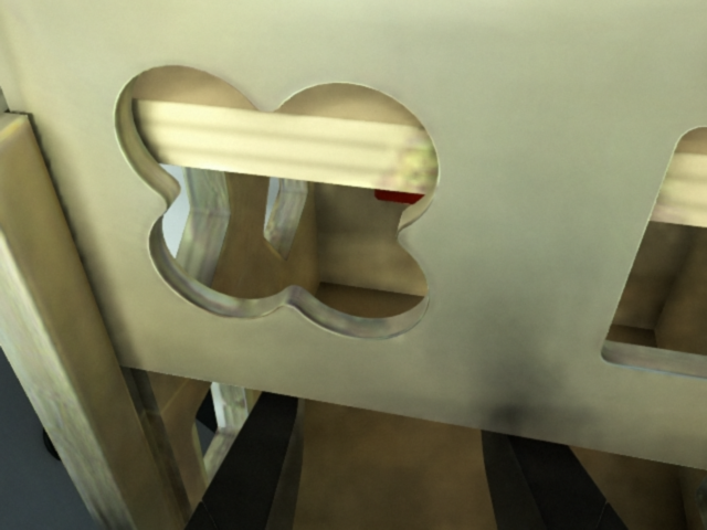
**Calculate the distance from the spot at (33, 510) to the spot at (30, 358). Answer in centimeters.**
Around 136 centimetres.

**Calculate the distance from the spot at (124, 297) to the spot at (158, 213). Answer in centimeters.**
Around 2 centimetres.

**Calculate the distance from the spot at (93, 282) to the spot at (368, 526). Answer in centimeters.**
Around 11 centimetres.

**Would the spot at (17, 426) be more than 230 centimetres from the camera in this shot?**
Nope.

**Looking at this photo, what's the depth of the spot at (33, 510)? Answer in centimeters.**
I'd estimate 125 centimetres.

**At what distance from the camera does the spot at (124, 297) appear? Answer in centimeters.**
Somewhere near 10 centimetres.

